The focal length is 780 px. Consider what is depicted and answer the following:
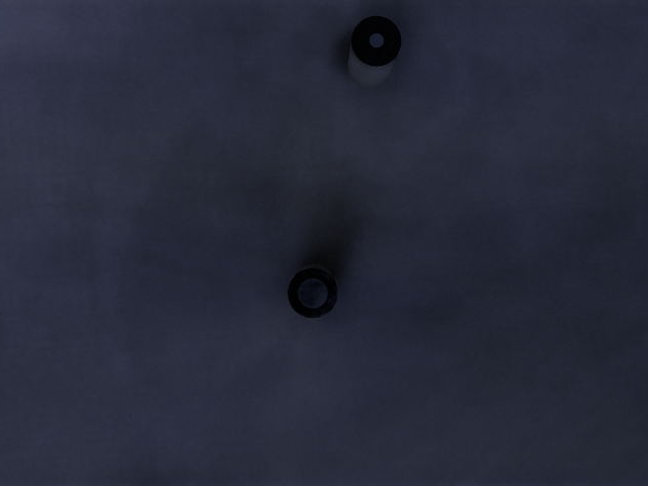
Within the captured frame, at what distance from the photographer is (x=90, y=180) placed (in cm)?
13.8

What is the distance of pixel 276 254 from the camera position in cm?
13.9

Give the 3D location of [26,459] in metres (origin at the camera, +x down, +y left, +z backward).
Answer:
(0.038, 0.052, -0.139)

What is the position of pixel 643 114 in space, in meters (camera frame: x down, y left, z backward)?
(-0.023, -0.057, -0.138)

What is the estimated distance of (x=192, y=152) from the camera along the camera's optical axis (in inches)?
5.44

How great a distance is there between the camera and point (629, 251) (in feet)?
0.46

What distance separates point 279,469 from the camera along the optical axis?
139 mm

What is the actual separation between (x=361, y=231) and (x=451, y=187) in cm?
1.8

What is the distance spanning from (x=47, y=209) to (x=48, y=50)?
0.03 metres

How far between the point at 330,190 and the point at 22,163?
0.05 metres

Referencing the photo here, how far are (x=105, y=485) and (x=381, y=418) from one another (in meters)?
0.05

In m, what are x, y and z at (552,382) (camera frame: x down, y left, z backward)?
(0.025, -0.041, -0.139)

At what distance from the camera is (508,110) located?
13.8cm

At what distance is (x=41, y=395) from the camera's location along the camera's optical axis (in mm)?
139

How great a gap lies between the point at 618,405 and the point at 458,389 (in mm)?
29

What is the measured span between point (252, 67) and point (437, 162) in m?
0.04

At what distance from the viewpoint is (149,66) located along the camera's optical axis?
0.14 metres

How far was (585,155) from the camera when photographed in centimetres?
13.9
